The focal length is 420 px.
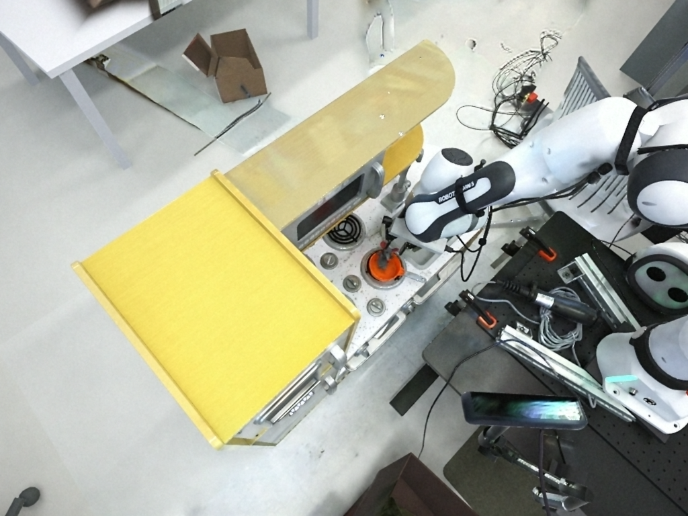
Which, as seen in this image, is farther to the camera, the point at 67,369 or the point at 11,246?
the point at 11,246

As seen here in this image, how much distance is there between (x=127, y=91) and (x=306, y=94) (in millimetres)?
918

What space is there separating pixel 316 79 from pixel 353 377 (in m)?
1.587

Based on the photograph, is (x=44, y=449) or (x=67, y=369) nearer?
(x=44, y=449)

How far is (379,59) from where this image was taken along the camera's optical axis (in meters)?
2.367

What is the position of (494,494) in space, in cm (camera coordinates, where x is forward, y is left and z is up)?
(148.9, -53.8, -84.8)

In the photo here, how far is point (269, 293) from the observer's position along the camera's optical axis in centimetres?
68.8

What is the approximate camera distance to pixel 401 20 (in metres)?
2.521

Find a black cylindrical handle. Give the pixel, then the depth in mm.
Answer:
(583, 312), 981 mm

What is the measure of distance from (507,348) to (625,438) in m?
0.309

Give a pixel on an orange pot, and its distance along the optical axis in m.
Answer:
(392, 267), 1.186 m

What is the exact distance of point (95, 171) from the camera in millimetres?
1924

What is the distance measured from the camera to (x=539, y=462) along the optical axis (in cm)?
62.6

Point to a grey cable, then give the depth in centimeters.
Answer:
(543, 314), 99.4 centimeters

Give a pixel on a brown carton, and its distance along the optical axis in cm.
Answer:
(232, 53), 224.7 cm

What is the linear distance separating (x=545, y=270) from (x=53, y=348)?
1738mm

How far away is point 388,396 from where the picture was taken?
1606mm

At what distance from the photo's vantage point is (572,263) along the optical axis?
104.7 centimetres

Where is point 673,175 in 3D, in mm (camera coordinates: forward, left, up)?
(482, -382, 95)

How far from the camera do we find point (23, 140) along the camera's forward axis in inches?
77.41

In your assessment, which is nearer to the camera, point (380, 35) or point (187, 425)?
point (187, 425)
